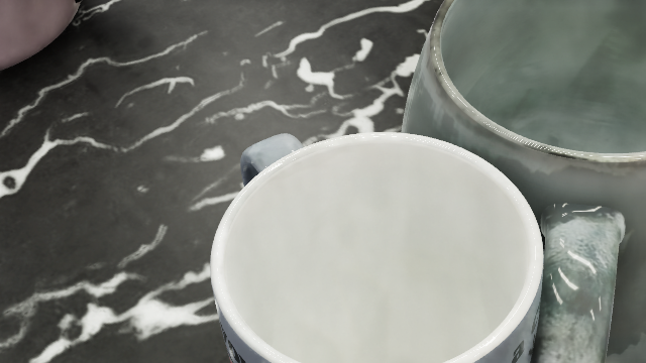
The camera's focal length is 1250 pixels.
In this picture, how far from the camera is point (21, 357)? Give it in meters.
0.353
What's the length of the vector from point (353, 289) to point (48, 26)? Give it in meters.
0.179
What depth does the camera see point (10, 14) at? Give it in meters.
0.417
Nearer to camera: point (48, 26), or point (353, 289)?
point (353, 289)
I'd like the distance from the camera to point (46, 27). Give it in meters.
0.432
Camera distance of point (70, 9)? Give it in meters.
0.440
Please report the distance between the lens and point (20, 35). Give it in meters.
0.424
